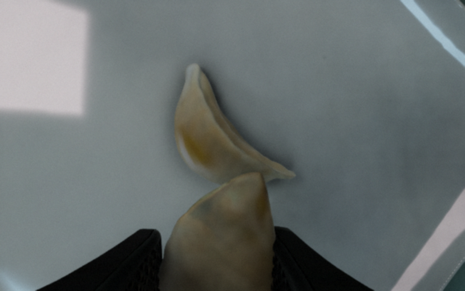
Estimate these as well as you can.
How far forward along the gripper's pointing direction does the tan dumpling seen at (227, 148) sit relative to the gripper's fingertips?
Answer: For the fingertips to be even with the tan dumpling seen at (227, 148), the arm must advance 2.8 centimetres.
how about the tan dumpling seen at (227, 148), up or down from the tool axis in the gripper cam?
Answer: In the gripper's camera frame, the direction toward the tan dumpling seen at (227, 148) is up.
Need the left-right offset of the tan dumpling seen at (227, 148) wrt the fingertips.
Answer: For the fingers to line up with the tan dumpling seen at (227, 148), the hand should shift 0.4 centimetres right.
